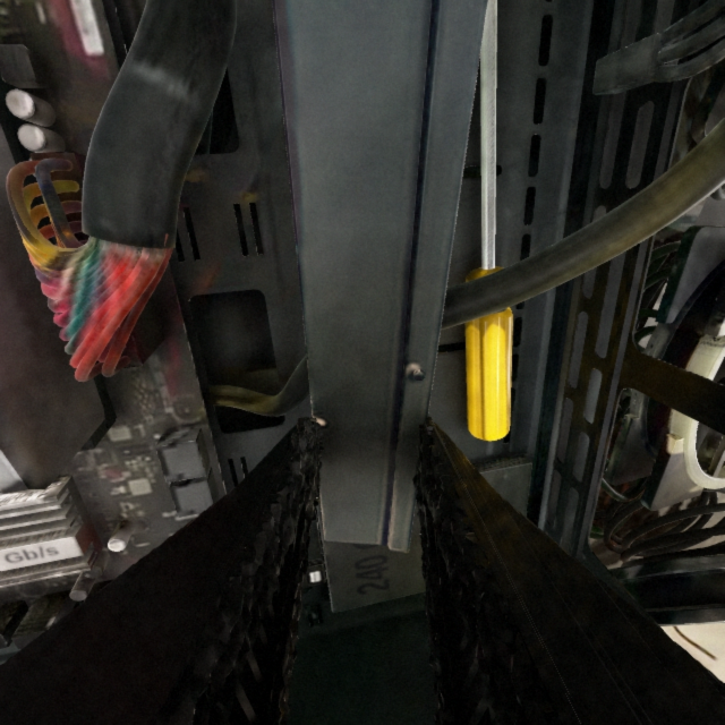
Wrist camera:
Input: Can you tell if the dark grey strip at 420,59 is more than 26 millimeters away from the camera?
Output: yes
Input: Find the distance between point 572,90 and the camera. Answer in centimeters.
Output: Its depth is about 13 centimeters.
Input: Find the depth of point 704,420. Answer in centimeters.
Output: The depth is 10 centimeters.
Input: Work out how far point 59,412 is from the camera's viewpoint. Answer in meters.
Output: Point 59,412 sits about 0.10 meters away.
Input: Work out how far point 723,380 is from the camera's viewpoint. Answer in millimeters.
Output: It's roughly 174 millimeters from the lens.
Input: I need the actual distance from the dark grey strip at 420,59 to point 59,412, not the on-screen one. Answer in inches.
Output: Estimated: 4 inches.
